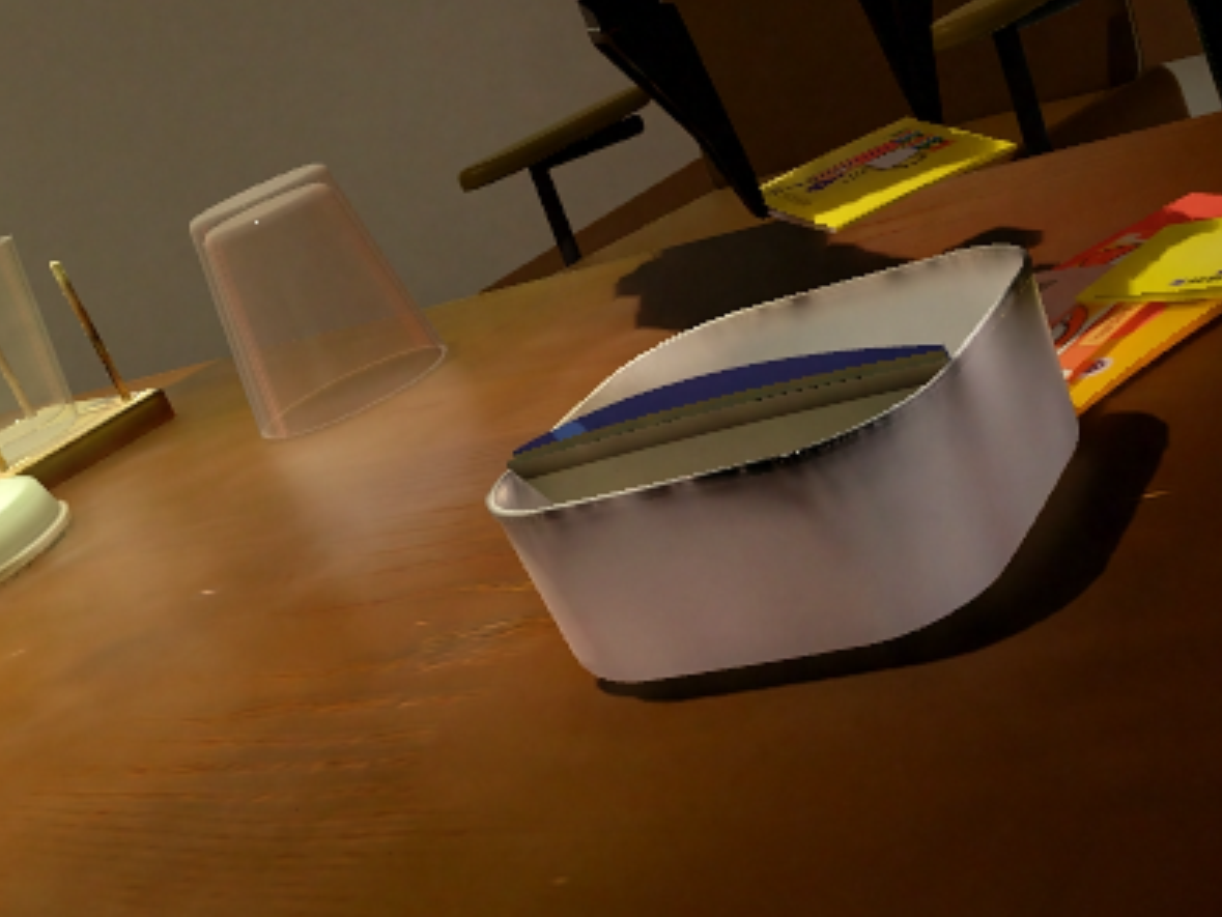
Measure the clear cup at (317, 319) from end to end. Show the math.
True span ~ 11.6 cm
Edge pixels: (252, 187), (363, 410)
Span in the image = sqrt((363 - 252)**2 + (410 - 187)**2) = 249 px
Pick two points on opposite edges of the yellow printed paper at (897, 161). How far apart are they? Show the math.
True span ~ 6.1 cm
Edge pixels: (779, 217), (966, 130)
Span in the image = sqrt((966 - 779)**2 + (217 - 130)**2) = 206 px
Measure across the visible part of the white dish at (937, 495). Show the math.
True span ~ 13.8 cm
Edge pixels: (519, 557), (1072, 402)
Span in the image = sqrt((1072 - 519)**2 + (557 - 402)**2) = 574 px
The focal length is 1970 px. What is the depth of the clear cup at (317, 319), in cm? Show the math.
Depth = focal length * true span / span in the image = 1970 * 11.6 / 249 = 91.8 cm
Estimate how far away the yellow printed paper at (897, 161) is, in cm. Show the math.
Depth = focal length * true span / span in the image = 1970 * 6.1 / 206 = 58.3 cm
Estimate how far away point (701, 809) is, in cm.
40.2
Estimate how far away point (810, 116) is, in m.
2.237
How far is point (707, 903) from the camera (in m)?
0.366
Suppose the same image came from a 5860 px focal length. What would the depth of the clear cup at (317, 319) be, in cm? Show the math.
Depth = focal length * true span / span in the image = 5860 * 11.6 / 249 = 273.0 cm
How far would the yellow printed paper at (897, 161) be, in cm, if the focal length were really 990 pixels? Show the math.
Depth = focal length * true span / span in the image = 990 * 6.1 / 206 = 29.3 cm
